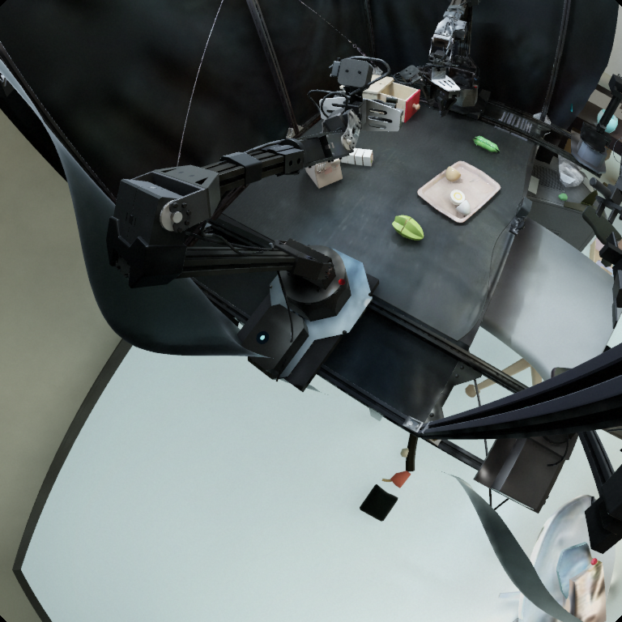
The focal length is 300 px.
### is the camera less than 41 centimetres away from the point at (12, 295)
Nope

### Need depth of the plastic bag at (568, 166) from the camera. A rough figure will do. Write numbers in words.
Eighty-five centimetres

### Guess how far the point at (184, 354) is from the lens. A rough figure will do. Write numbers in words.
Thirty-one centimetres

